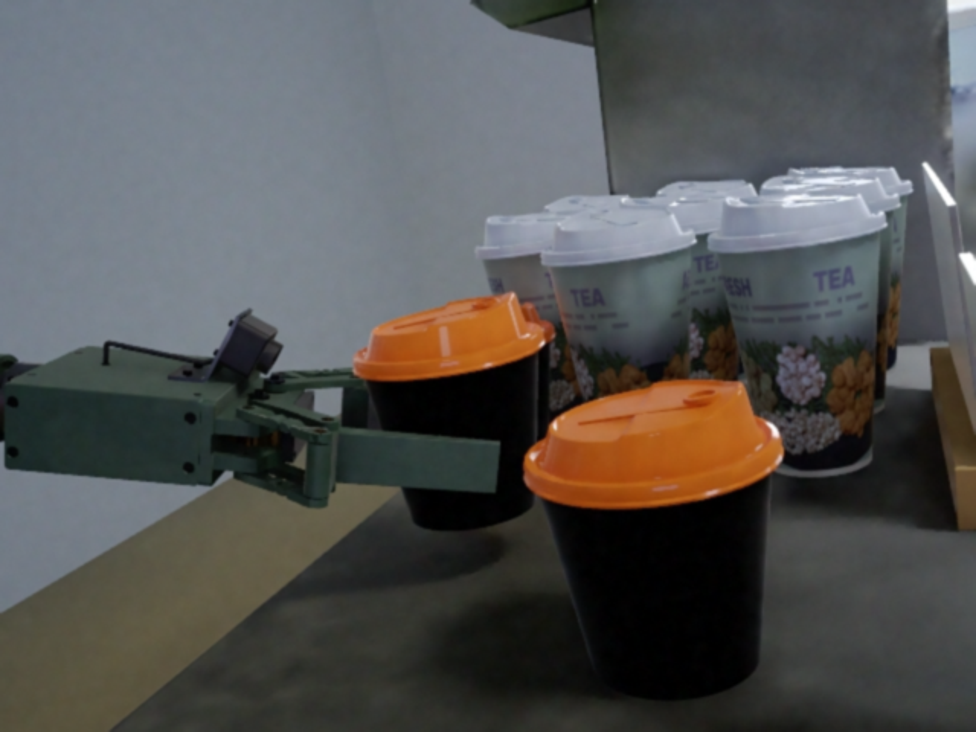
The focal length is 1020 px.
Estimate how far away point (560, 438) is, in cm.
35.4
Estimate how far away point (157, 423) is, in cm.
45.1
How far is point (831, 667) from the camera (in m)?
0.362
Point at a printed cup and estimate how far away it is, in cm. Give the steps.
Position in the image: (781, 345)
Edges: (798, 247), (828, 475)
Size in pixels = √((828 − 798)² + (475 − 247)²) = 230 px
Actual size ≈ 12.7 cm
Depth = focal length × actual size / size in pixels = 1020 × 12.7 / 230 = 56.3 cm
